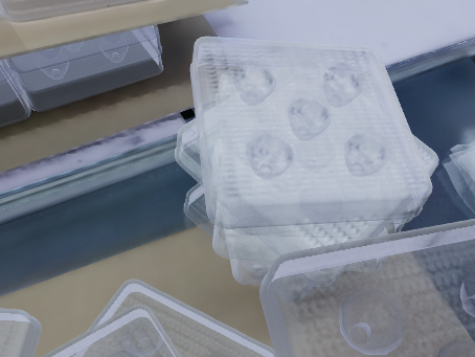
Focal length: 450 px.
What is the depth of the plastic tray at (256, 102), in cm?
22.0
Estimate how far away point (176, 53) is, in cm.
37.6
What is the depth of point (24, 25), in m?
0.27
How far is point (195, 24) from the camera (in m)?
0.40
